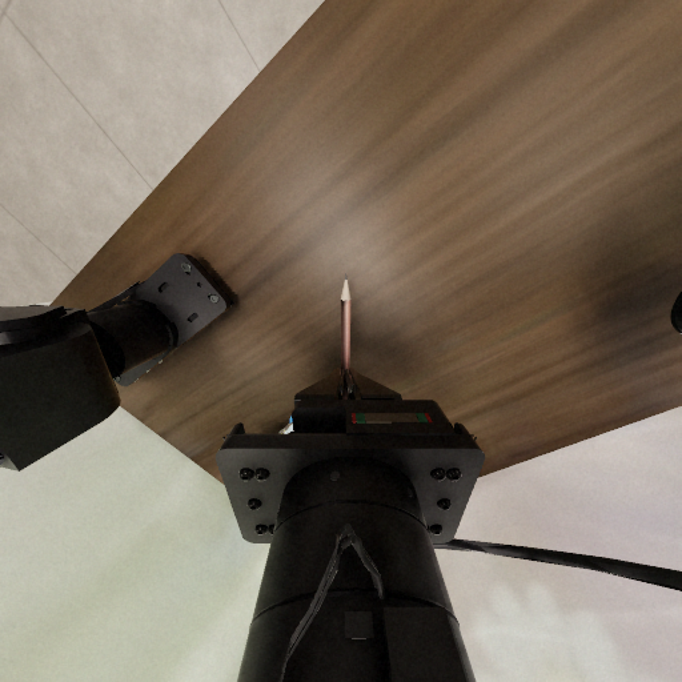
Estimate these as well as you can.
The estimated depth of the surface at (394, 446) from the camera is 74 millimeters.
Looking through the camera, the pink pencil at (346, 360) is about 165 millimeters away.
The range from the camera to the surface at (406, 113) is 180 millimeters.
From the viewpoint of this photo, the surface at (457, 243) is 218 millimeters away.
